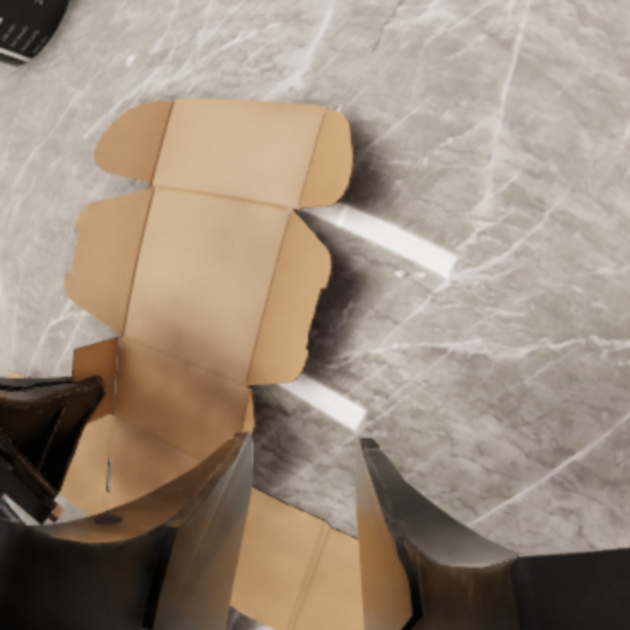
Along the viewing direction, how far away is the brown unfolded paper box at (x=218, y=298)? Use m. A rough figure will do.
About 0.26 m.
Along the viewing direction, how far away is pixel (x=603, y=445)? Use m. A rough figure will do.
About 0.19 m.
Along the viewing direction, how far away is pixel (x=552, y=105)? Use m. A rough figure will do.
About 0.19 m.
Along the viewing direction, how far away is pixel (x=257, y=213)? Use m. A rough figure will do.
About 0.25 m.
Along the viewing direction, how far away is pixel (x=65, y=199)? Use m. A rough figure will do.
About 0.32 m.
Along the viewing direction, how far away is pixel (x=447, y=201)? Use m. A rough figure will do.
About 0.22 m.
